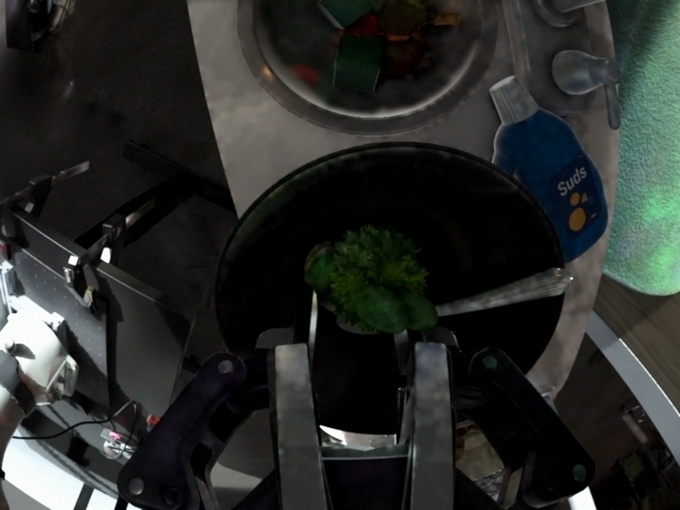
Prompt: Could you estimate how far the spot at 577,82 is from the camera? Use inches. Number only.
Response: 4.8

Prompt: Tell me which of the spoon at pixel 548,284 and the dark green block at pixel 357,57 sits nearer to the lens.
Response: spoon

Prompt: Camera distance of the spot at 309,431? Use inches. Number only.
Response: 2.7

Prompt: What's the range from the camera to the spot at 608,329? Use inches. Number only.
Response: 25.9

Prompt: From where the camera is, is the spot at 299,340 the more distant one compared to the spot at 132,323? Reply YES or NO.
Response: NO

Prompt: distance camera the spot at 331,400
Use inches. Number only.
Response: 7.4

Prompt: what is distance of the spot at 180,414 to the camera
Use inches. Number only.
Response: 2.9

